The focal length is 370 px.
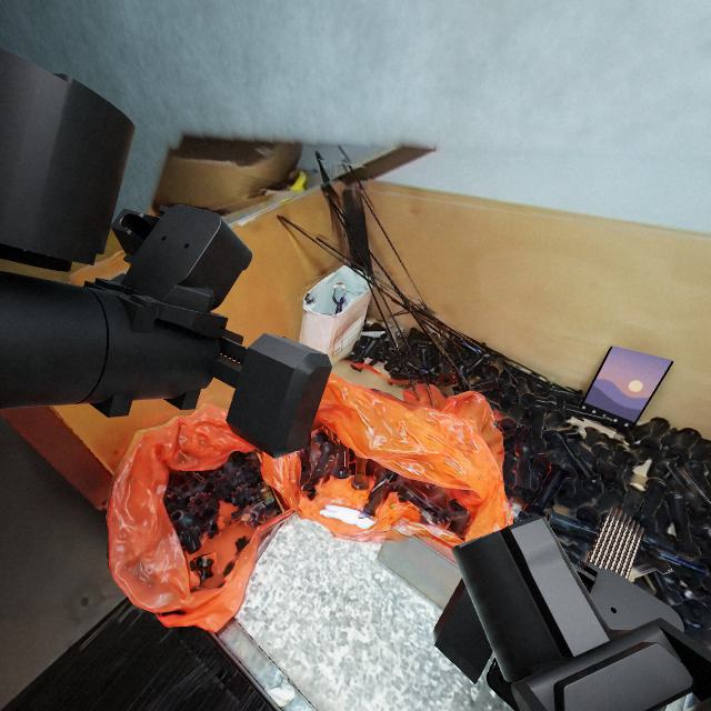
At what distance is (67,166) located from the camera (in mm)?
129

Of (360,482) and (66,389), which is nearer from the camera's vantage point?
(66,389)

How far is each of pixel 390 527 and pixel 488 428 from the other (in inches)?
6.95

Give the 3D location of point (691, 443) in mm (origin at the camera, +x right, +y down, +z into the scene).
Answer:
(501, 132, 546)

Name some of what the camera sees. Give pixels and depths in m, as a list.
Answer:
- loose black rods (409,308): 0.593 m
- black plastic tube (612,470): 0.481 m
- rectangular screen (608,391): 0.575 m

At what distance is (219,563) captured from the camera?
1.498 ft

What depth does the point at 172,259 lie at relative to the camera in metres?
0.20

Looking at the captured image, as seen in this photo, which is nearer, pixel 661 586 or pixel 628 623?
pixel 628 623

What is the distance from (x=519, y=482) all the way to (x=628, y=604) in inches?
9.87

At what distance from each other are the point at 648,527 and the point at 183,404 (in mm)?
553

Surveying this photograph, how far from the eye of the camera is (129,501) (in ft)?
1.44

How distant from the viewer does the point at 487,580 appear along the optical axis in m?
0.18

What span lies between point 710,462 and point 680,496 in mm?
110

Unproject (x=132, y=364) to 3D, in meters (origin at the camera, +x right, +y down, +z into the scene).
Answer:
(-0.106, 0.005, 0.175)

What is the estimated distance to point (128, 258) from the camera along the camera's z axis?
20.9 cm

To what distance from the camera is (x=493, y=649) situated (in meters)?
0.18

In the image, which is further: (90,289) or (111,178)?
(90,289)

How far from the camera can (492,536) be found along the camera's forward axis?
19.0cm
